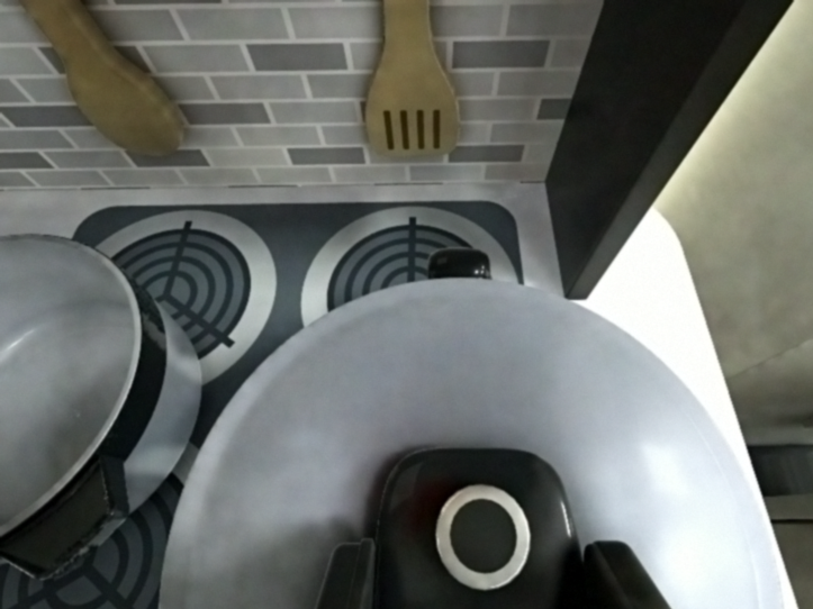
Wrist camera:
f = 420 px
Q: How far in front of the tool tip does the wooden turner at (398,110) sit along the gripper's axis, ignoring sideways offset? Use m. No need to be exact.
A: The wooden turner at (398,110) is 0.15 m ahead.
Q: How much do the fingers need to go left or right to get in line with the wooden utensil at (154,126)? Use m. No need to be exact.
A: That's 0.15 m left.
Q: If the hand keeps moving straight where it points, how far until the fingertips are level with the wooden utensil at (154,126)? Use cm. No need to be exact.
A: Roughly 15 cm.
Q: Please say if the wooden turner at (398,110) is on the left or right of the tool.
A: Left, no doubt.
